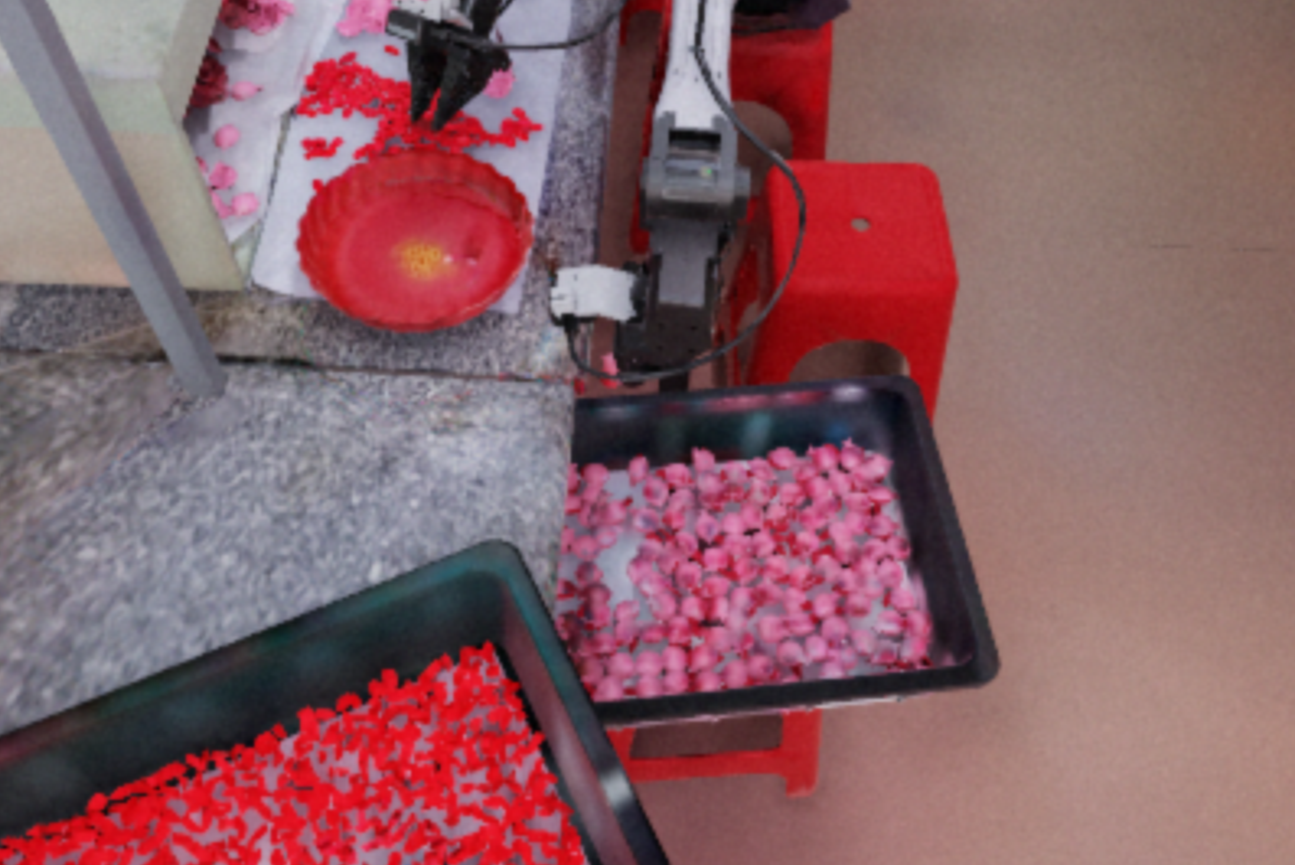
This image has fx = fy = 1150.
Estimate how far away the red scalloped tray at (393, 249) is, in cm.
123.2
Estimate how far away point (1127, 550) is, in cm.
194.2
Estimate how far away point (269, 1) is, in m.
1.436
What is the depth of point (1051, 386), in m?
2.122
